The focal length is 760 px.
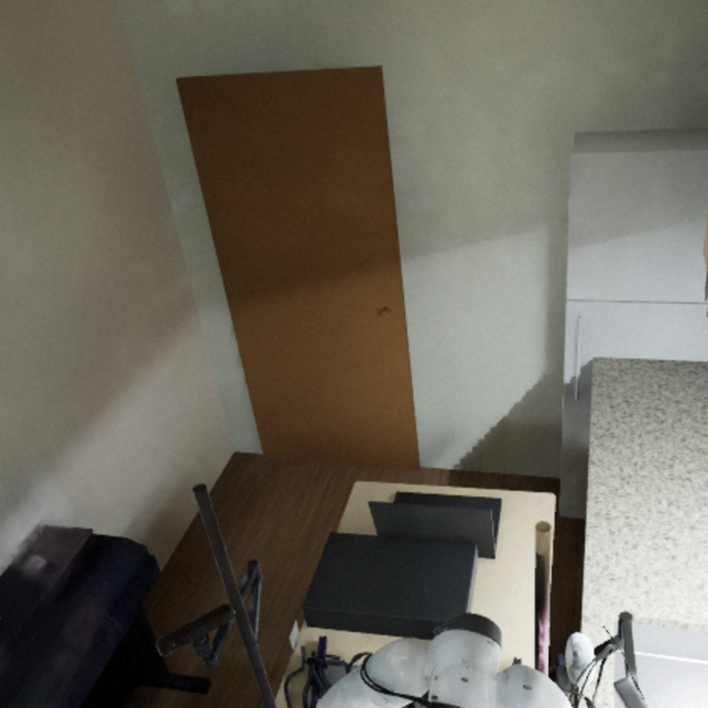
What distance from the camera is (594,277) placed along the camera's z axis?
2964mm

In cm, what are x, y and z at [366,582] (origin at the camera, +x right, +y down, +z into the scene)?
(4.0, 65.9, 217.8)

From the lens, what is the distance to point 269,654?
10.398 ft

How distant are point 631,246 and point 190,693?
2.463m

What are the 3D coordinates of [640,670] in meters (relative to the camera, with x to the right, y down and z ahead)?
(0.791, 0.874, 2.047)

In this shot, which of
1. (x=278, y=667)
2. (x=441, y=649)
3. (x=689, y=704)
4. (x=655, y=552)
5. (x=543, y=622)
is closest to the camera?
(x=441, y=649)

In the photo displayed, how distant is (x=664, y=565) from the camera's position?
2.138m

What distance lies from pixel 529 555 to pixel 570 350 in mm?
1129

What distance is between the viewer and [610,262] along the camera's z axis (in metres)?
2.916

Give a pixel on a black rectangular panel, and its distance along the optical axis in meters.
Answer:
[427, 520], 2.230 meters

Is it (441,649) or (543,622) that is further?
(543,622)

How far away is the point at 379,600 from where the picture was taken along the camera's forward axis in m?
2.115

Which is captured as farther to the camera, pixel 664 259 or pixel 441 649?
pixel 664 259

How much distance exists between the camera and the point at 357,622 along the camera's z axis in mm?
2110

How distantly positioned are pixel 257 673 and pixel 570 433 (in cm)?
198.6

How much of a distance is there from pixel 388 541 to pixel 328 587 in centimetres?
23.8

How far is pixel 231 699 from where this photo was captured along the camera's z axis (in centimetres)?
300.4

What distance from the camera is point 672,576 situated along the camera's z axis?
210.1 cm
